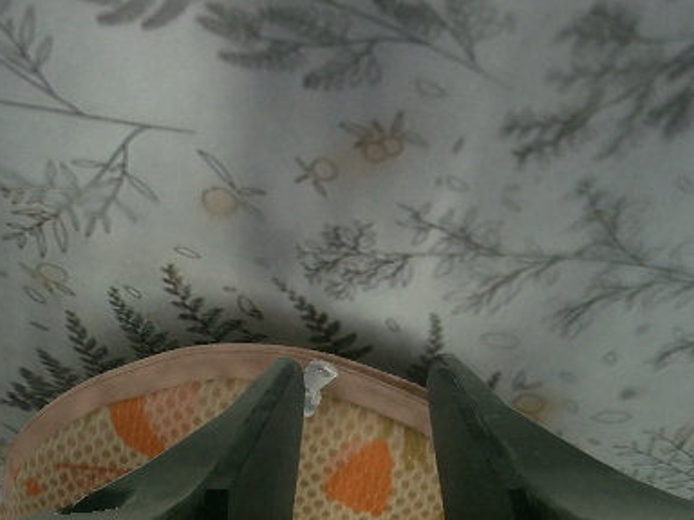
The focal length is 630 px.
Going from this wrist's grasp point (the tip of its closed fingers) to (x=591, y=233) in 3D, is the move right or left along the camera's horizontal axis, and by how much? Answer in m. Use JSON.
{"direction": "right", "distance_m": 0.055}

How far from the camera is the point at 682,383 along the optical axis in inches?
6.92

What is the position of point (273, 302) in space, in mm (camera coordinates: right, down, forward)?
(-20, 12, 172)

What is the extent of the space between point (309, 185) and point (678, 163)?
8.2cm

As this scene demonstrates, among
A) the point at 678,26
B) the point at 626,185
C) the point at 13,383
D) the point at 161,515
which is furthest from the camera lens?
the point at 13,383

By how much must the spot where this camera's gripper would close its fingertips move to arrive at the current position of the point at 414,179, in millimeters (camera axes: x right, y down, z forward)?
(12, -38, 5)

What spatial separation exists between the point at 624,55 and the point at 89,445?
6.25 inches

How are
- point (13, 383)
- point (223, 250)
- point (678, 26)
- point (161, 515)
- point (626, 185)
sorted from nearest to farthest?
point (161, 515), point (678, 26), point (626, 185), point (223, 250), point (13, 383)

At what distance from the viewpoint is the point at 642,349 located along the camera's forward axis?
0.557 ft

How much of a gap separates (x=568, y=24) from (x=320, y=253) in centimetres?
7.7

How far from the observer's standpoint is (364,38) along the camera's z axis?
12.8 cm

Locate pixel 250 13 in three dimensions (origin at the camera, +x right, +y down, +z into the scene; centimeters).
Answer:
(-1.9, -5.0, 12.8)

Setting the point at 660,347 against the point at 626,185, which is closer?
the point at 626,185

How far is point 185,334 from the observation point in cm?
18.3

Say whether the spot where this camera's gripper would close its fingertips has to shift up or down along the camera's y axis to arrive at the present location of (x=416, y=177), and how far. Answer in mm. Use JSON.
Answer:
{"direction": "up", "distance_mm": 39}

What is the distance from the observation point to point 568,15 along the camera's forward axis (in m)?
0.122

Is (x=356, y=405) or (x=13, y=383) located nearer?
(x=356, y=405)

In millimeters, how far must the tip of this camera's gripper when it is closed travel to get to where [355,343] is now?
38

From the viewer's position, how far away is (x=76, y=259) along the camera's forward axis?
17.0 centimetres

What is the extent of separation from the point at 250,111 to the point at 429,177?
1.69 inches

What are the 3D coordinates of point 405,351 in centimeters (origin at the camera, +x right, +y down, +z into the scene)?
(1.7, 2.6, 17.9)

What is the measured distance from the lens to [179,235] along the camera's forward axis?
162 millimetres

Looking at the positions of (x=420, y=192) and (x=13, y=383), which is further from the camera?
(x=13, y=383)

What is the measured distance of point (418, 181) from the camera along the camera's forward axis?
146 mm

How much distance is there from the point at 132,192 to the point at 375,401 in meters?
0.080

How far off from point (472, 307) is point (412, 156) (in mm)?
47

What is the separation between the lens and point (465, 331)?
17.2 centimetres
